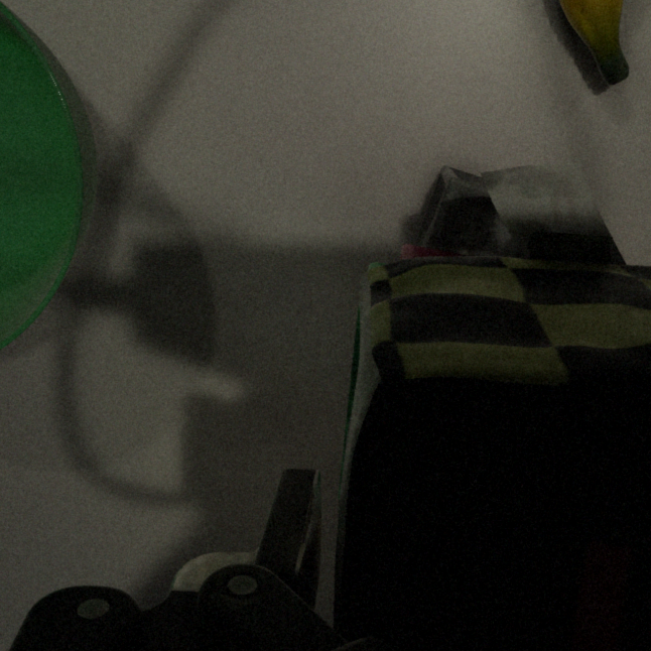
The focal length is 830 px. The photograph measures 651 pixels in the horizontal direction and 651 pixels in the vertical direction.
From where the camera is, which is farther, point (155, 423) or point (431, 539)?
point (155, 423)

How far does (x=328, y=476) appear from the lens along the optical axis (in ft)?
1.277

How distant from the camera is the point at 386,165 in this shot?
34.8cm

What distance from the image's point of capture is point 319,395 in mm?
379

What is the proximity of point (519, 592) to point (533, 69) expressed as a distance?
0.259 metres

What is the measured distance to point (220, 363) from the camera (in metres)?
0.378

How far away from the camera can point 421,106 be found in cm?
34.1

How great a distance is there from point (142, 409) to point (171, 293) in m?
0.058

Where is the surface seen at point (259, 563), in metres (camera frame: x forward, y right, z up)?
(0.123, -0.010, -0.035)

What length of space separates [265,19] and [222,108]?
0.040 meters

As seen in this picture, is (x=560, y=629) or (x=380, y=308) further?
(x=380, y=308)

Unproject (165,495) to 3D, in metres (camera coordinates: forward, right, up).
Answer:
(0.399, -0.076, -0.081)

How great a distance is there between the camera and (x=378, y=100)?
0.341 metres

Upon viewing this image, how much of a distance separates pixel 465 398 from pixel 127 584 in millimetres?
338

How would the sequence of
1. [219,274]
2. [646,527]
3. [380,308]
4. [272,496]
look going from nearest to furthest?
[646,527] → [380,308] → [219,274] → [272,496]

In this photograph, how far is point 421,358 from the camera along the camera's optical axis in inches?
4.98

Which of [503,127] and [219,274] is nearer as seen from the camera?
[503,127]

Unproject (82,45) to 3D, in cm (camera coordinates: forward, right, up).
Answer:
(34.5, -10.2, 11.8)

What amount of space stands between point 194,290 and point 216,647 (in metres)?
0.273

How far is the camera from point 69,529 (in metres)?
0.408

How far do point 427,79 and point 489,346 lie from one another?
0.233 m

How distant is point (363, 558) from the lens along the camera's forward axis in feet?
0.417

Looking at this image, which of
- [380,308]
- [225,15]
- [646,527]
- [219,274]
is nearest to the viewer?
[646,527]
